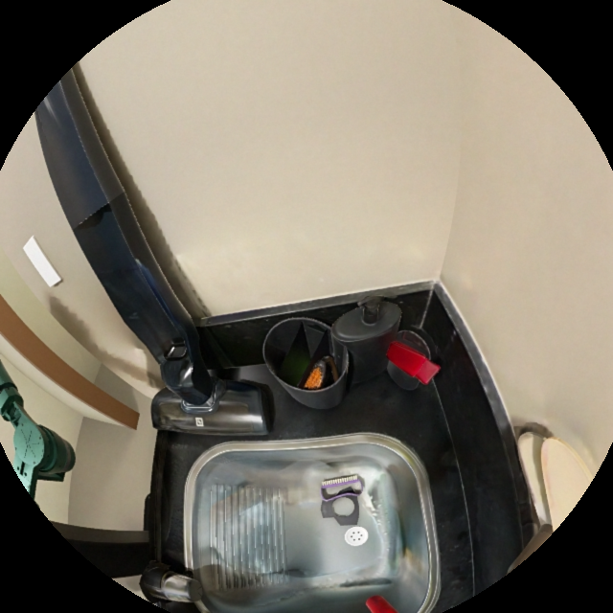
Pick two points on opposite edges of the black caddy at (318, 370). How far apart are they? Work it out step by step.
Actual size ≈ 16.8 cm
Endpoints: (276, 324), (343, 397)
Apparent size = sqrt((343 - 276)^2 + (397 - 324)^2) = 99 px
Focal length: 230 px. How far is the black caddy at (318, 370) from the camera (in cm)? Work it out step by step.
Distance = focal length * actual size / apparent size = 230 * 16.8 / 99 = 39.0 cm
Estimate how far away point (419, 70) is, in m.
0.133
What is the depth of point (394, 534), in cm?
30.8
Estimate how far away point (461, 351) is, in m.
0.281
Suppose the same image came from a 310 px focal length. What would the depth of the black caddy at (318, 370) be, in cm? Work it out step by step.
Distance = focal length * actual size / apparent size = 310 * 16.8 / 99 = 52.6 cm
